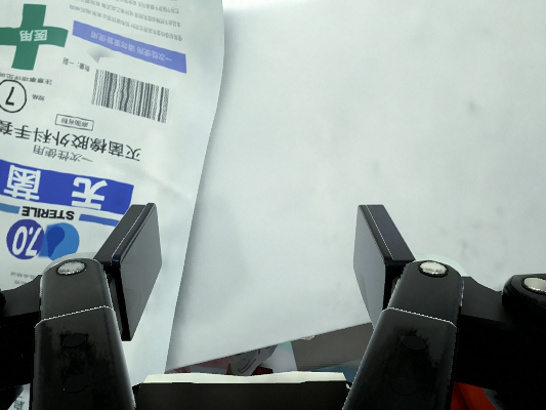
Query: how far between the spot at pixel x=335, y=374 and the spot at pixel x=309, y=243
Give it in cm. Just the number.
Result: 16.1
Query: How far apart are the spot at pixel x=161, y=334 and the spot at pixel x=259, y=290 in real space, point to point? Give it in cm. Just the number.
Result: 5.0
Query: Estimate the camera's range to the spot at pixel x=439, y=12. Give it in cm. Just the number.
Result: 26.4
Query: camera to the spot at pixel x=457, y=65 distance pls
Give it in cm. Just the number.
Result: 25.6
